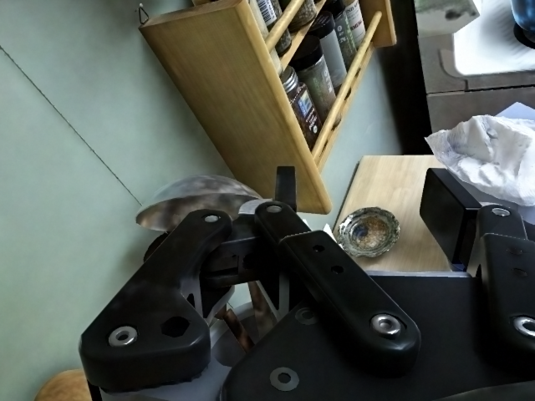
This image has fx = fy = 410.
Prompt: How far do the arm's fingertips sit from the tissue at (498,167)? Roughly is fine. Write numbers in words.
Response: thirty-six centimetres

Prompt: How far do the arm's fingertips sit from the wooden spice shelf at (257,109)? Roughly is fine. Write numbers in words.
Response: nineteen centimetres

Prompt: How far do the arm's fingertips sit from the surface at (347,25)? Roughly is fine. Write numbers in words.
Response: forty-one centimetres

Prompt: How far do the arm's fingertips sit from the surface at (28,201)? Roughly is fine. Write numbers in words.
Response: twenty-one centimetres

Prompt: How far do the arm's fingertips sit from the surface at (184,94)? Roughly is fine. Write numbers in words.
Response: twenty-five centimetres

